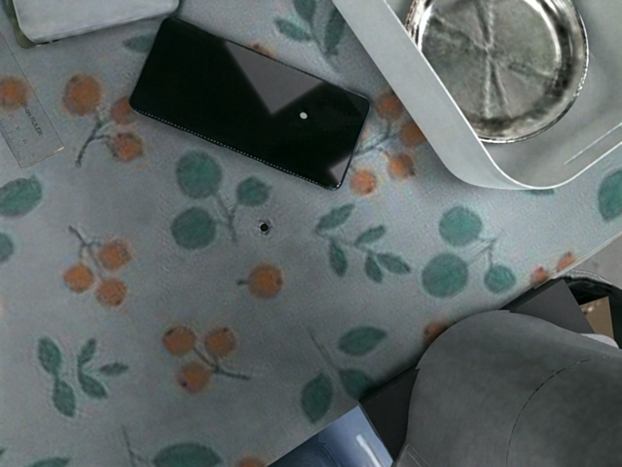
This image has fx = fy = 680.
1. Let me know the depth of the surface at <222, 58>. Answer in centimetres.
47.9 cm
2. Given 30 cm, is the black smartphone near <280, 120> nearer the camera than that? (yes/no)
no
3. What distance is the surface at <447, 86> from the camera at, in centimetres?
49.8 cm
4. Compute the depth of the surface at <424, 203> in camera coordinates. Answer in centimetres.
49.5 cm
5. Give me the range from the camera to the surface at <1, 14>. Answer in centimetres.
47.2 cm
